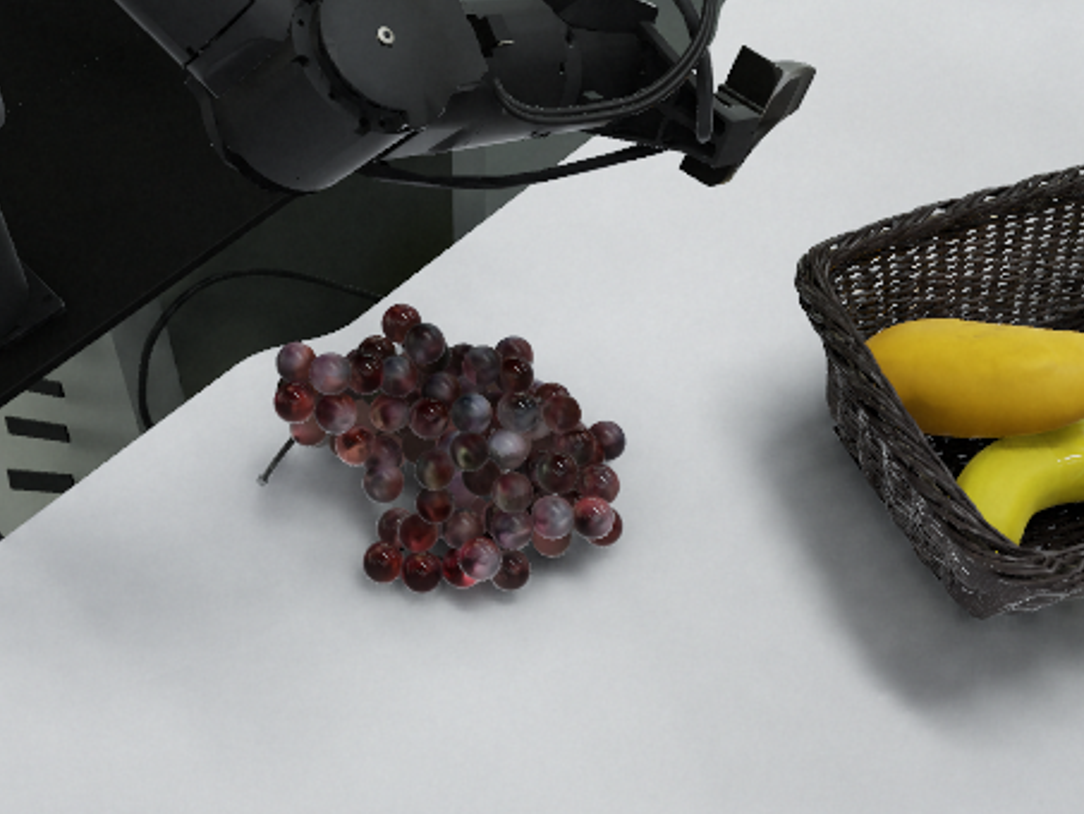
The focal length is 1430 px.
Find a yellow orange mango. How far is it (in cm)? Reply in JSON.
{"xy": [972, 362], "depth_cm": 63.7}
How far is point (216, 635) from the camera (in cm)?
63.8
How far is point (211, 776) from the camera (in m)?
0.59
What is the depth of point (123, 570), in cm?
66.2
